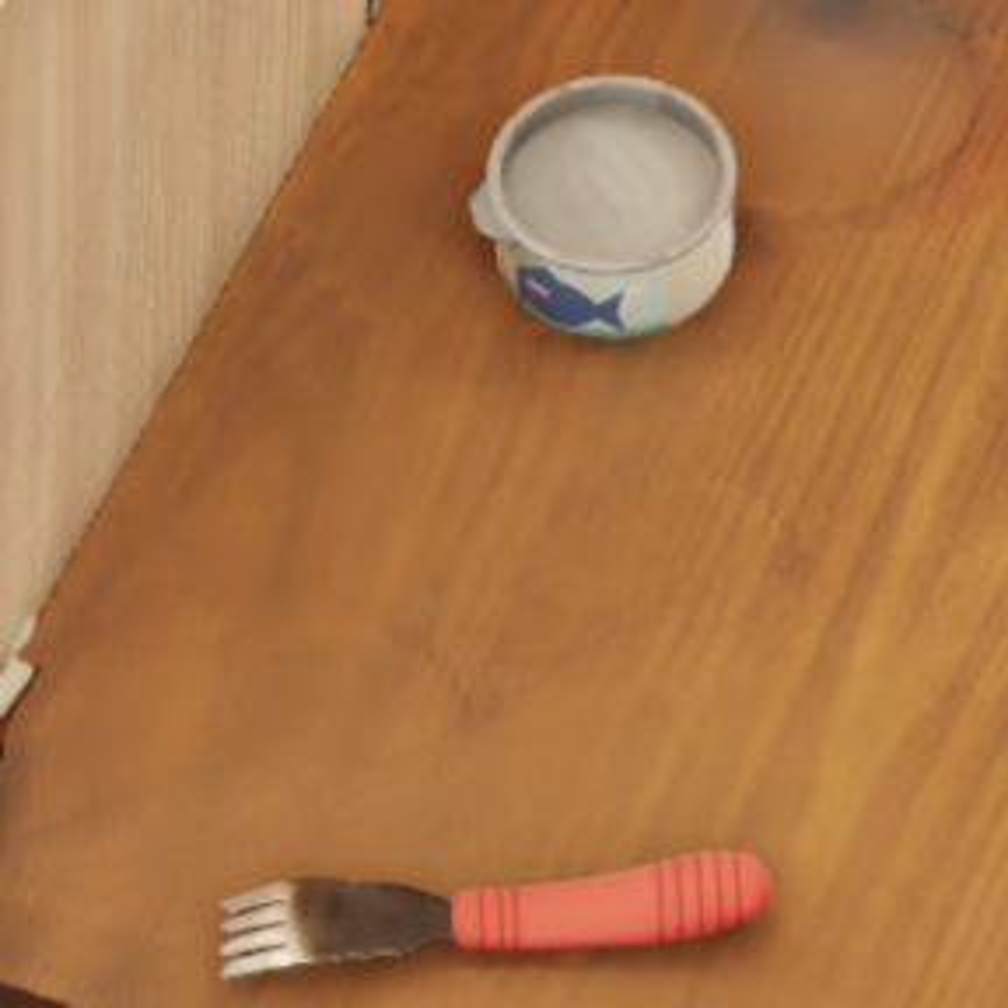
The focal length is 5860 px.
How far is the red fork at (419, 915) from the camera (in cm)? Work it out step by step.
Actual size: about 13.8 cm
Endpoints: (221, 932), (769, 886)
Size in pixels = sqrt((769 - 221)^2 + (932 - 886)^2) = 550 px
Depth = focal length * actual size / size in pixels = 5860 * 13.8 / 550 = 147.0 cm
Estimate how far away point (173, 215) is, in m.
1.537
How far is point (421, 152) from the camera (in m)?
1.617
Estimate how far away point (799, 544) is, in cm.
154.3
